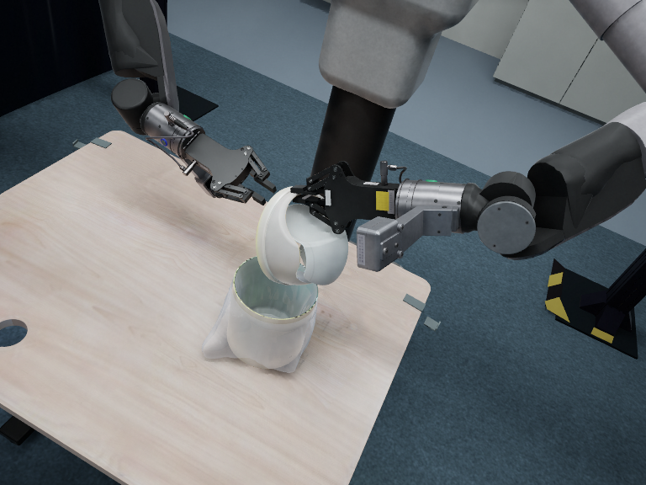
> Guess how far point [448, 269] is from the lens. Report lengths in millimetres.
Its depth is about 1973 mm.
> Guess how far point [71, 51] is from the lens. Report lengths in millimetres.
Its depth is about 2171 mm.
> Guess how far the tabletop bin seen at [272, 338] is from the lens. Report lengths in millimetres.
Its depth is about 755 mm.
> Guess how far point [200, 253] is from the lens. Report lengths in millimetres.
Its depth is about 962 mm.
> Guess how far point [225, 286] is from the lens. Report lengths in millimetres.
Its depth is about 919 mm.
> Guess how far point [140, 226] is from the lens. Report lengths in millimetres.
Its depth is about 977 mm.
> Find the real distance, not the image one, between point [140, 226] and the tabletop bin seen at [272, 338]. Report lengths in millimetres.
Around 393 mm.
